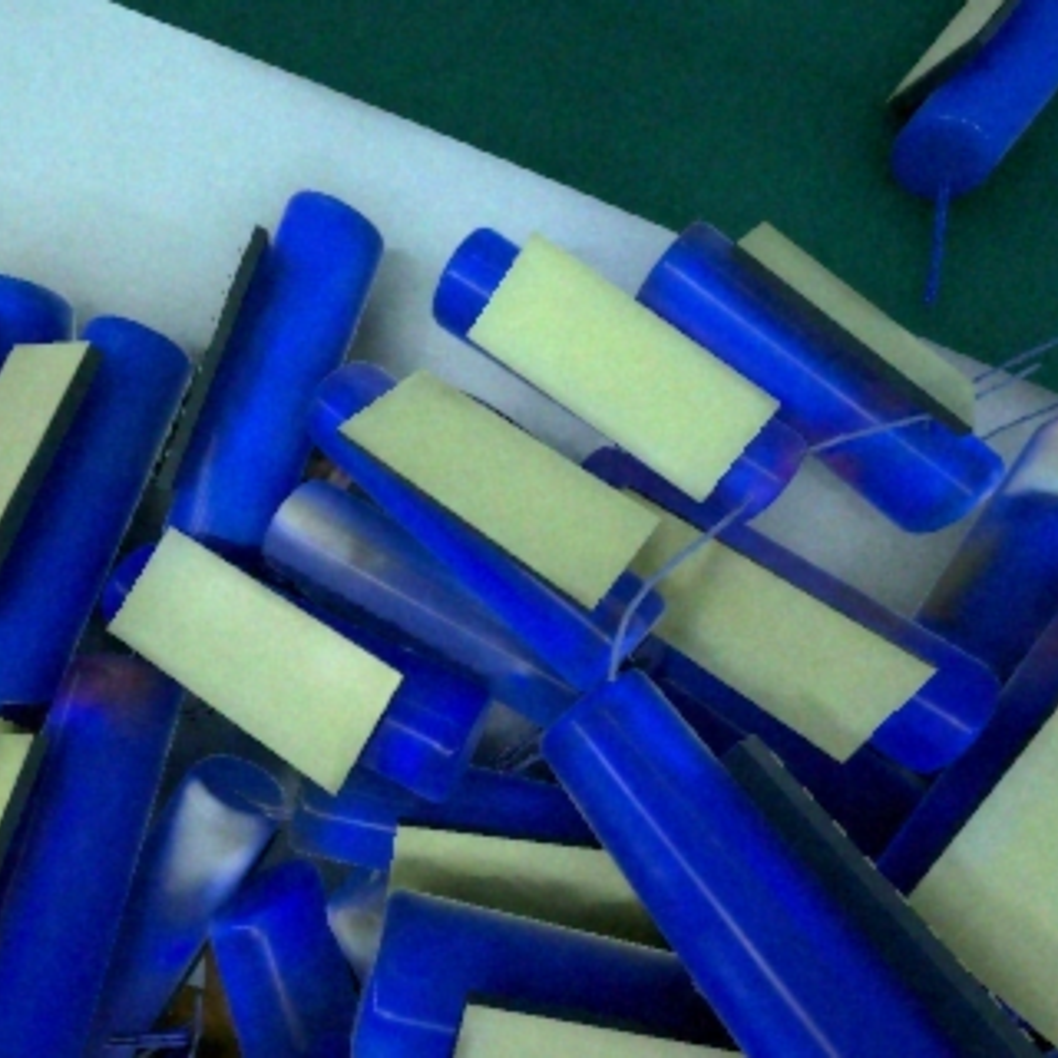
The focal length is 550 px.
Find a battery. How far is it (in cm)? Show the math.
Position in the image: (781, 910)
Endpoints: (694, 985), (852, 842)
Size in pixels = √((852 - 694)² + (985 - 842)²) = 213 px
Actual size ≈ 2.3 cm
Depth = focal length × actual size / size in pixels = 550 × 2.3 / 213 = 5.9 cm
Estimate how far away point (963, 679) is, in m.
0.073
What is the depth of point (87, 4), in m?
0.121
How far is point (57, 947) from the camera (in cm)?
7.5
